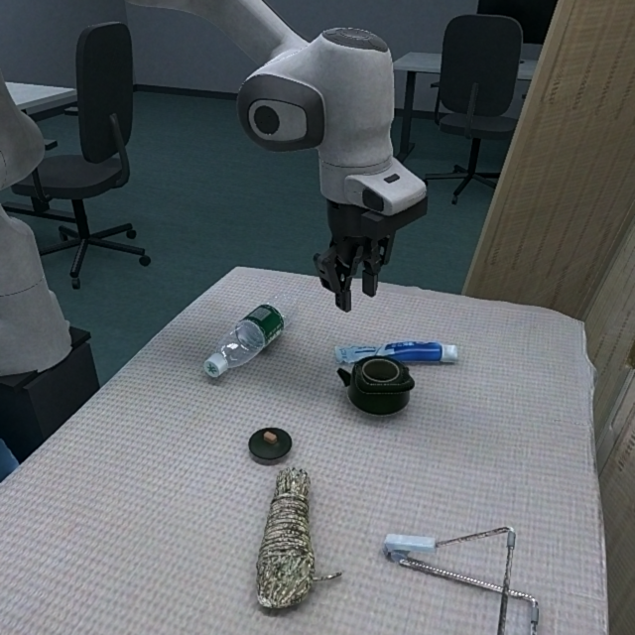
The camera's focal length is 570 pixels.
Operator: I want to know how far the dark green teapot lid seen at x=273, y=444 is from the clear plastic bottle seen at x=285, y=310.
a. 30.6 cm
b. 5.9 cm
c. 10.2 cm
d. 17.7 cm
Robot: a. 30.6 cm
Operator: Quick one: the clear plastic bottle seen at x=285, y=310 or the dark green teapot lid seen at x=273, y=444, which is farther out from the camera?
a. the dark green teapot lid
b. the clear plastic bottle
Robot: b. the clear plastic bottle
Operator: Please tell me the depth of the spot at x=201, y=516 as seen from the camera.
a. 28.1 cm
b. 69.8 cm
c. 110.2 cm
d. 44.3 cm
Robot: b. 69.8 cm
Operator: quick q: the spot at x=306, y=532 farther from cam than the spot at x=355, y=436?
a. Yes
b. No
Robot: b. No
